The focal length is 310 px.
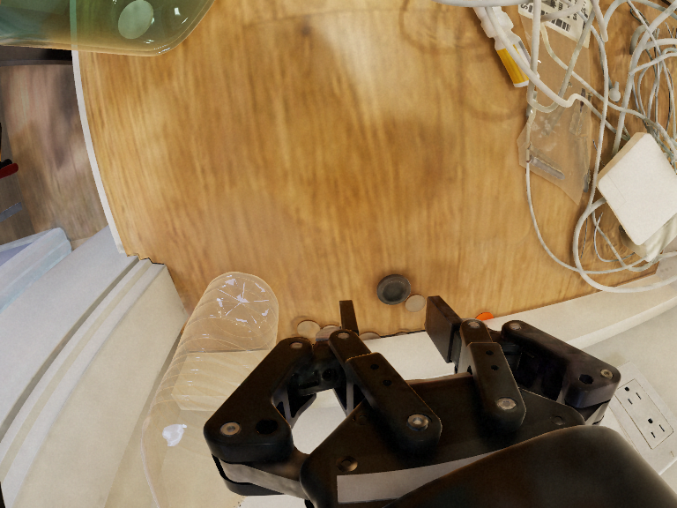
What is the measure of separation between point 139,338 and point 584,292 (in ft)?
1.357

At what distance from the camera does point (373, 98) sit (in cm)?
18.0

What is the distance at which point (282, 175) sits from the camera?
0.658ft

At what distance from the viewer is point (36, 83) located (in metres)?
0.664

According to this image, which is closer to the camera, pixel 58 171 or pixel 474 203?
pixel 474 203

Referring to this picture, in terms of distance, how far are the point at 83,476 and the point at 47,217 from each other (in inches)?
56.44

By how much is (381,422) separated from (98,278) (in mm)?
232

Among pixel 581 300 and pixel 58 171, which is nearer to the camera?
pixel 581 300

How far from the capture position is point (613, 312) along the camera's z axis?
229mm

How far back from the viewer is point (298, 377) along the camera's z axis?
0.365ft

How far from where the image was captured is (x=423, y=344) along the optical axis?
0.251 m

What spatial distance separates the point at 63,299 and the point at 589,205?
0.432m

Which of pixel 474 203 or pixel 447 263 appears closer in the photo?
pixel 474 203

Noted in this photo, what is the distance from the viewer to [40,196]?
2.873 feet

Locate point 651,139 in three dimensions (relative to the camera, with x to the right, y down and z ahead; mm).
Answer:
(250, -91, 144)

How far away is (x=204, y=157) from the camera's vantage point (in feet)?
0.627

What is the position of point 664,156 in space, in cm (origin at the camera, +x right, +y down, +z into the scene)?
(26.3, -7.9, 14.1)
